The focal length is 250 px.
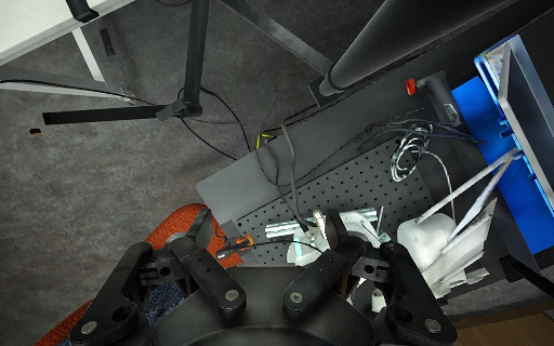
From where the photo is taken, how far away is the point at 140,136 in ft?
4.700

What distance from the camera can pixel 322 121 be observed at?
1.913ft

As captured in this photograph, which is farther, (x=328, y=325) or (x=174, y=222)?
(x=174, y=222)

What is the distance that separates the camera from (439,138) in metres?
0.570

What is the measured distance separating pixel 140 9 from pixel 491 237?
1709mm

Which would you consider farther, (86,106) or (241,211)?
(86,106)

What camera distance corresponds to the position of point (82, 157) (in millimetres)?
1495

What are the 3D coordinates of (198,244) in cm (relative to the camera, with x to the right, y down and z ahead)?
(-4.8, 4.4, 15.5)

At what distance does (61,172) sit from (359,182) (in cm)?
178.4

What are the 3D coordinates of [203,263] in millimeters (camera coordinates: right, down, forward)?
(-34, 42, 117)

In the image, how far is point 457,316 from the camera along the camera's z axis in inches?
59.67

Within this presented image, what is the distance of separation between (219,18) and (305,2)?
17.04 inches

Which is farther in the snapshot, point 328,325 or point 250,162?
point 250,162

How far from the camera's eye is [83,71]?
4.511 ft

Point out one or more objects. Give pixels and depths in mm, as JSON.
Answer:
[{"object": "white curved equipment", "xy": [433, 255], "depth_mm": 518}]

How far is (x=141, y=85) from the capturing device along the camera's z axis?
1.365 metres

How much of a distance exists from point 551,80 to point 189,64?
0.582 meters

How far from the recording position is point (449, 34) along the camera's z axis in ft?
3.861
